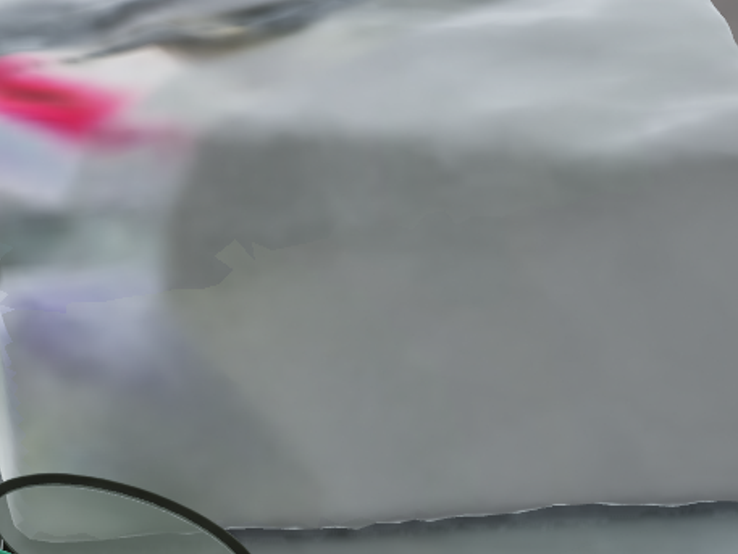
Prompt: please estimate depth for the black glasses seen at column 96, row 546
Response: about 1.80 m

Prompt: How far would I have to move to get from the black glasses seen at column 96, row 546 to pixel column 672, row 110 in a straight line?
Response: about 0.25 m

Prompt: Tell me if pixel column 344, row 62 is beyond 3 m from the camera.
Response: no

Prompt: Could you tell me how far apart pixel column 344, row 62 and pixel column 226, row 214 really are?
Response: about 0.09 m

